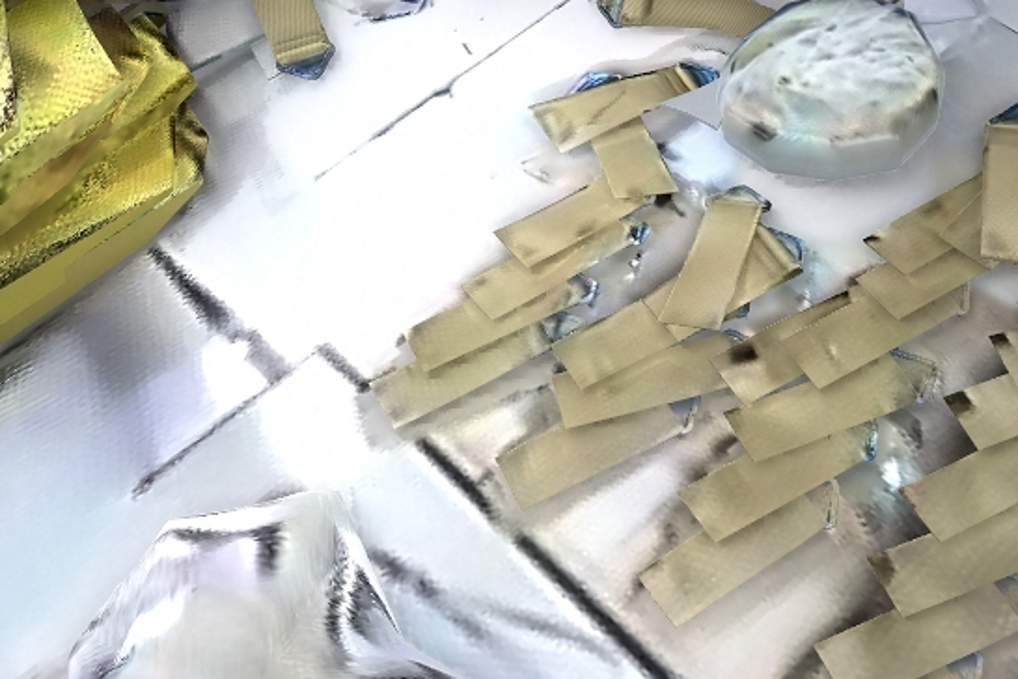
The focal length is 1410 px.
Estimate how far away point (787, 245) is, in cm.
89.5
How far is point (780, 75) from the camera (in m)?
0.907
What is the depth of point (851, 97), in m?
0.890
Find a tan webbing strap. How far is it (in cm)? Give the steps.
Location: (293, 30)
Edge pixels: (270, 45), (322, 25)
Size in the image = √((322 - 270)² + (45 - 25)²) = 56 px
Physical size ≈ 4.0 cm
Depth = focal length × physical size / size in the image = 1410 × 4.0 / 56 = 100.7 cm
